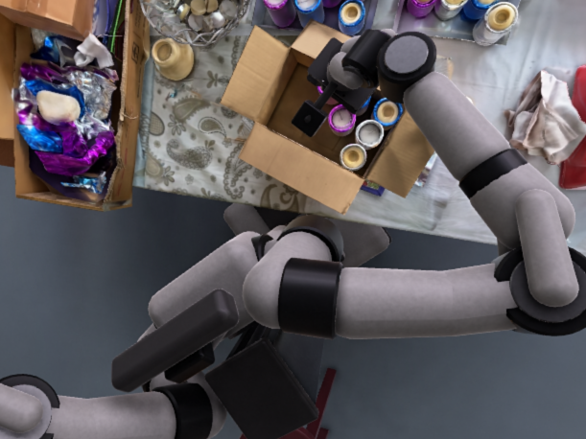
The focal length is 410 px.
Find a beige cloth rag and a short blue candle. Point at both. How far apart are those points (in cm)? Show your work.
Beige cloth rag: at (550, 128), depth ≈ 74.5 cm
Short blue candle: at (346, 23), depth ≈ 81.8 cm
Gap in the image plane ≈ 42.1 cm
Depth gap = 81.8 − 74.5 = 7.3 cm
Straight-line distance = √(gap in the image plane² + depth gap²) = √(42.1² + 7.3²) = 42.7 cm
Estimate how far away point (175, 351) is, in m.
0.444
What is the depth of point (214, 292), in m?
0.441
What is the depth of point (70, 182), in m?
0.993
